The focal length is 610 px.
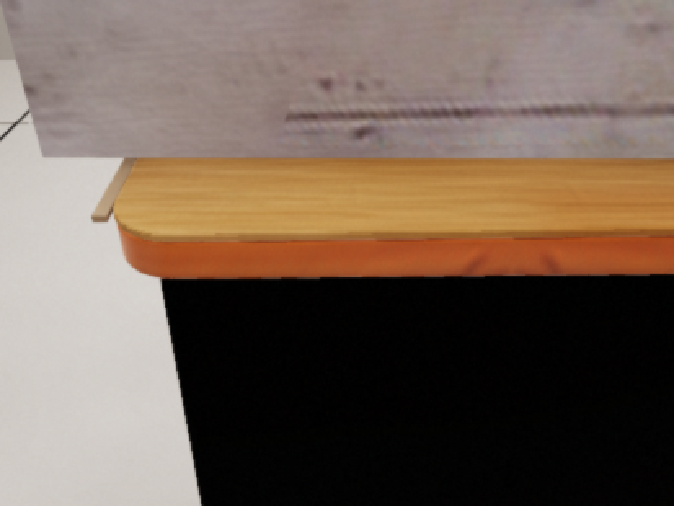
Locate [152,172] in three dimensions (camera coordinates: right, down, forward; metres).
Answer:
(-0.056, -0.025, 0.179)

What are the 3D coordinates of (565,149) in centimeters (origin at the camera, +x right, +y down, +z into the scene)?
(6.7, -3.1, 18.4)

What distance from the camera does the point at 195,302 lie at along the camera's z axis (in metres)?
0.168

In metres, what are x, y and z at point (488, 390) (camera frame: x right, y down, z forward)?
(0.046, 0.042, 0.193)

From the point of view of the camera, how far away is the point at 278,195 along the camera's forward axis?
0.168 meters

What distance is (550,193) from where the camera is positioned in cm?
17.0

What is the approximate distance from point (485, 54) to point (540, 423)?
0.117 metres

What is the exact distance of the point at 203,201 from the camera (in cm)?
16.5

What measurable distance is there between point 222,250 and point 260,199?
1.9 cm

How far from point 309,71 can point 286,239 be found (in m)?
0.051

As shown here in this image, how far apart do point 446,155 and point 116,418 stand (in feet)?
3.245

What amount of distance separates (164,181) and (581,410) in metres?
0.147

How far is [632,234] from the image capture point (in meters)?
0.158

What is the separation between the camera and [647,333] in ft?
0.594

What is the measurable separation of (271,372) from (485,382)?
0.213ft

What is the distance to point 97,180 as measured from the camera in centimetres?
170.4

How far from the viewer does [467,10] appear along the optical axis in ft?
0.525

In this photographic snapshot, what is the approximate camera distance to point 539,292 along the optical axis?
171mm
